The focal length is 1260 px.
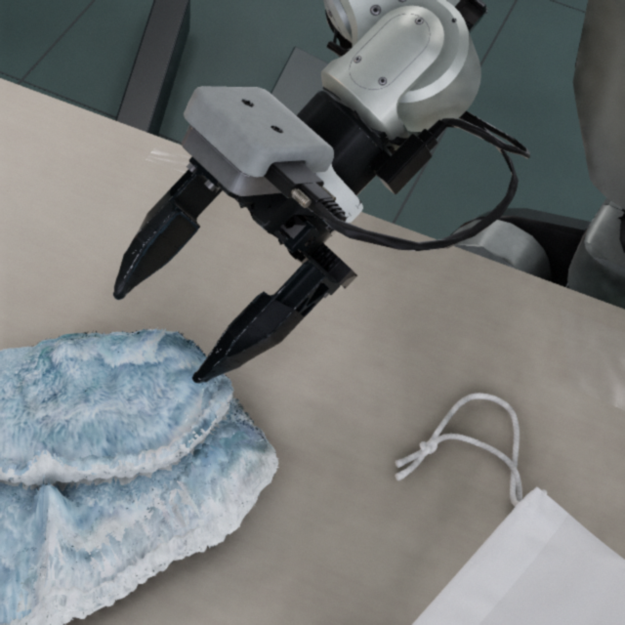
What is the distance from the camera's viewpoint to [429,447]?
2.141ft

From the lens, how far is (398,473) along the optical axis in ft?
2.12

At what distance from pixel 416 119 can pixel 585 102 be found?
164 millimetres

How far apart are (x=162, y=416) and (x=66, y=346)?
0.214 feet

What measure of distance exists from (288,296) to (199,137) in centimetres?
8.9

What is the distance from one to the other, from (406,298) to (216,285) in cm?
10.9

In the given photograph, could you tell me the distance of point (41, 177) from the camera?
0.75m

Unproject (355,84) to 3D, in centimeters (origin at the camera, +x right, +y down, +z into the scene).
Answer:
(2.0, -10.6, 58.8)

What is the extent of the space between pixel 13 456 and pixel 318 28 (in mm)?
1521

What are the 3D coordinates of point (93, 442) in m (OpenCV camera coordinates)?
(-0.104, 0.062, 0.599)

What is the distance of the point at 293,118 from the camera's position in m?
0.57

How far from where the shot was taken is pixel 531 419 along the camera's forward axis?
67.8 cm

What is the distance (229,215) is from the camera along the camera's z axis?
0.75m

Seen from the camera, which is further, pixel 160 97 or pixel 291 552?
pixel 160 97

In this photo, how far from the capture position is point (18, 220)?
2.389 feet

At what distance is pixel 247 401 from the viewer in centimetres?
66.7

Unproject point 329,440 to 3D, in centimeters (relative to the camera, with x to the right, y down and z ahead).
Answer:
(0.9, 6.7, 65.8)

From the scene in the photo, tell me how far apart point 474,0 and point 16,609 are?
43.3 centimetres

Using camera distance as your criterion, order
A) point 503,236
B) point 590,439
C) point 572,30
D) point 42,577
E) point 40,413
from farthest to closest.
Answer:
point 572,30
point 503,236
point 590,439
point 40,413
point 42,577

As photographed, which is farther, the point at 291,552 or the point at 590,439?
the point at 590,439

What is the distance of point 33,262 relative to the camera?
711 mm

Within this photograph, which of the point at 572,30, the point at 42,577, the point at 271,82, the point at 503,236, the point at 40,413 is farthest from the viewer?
the point at 572,30

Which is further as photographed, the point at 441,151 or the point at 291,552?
the point at 441,151
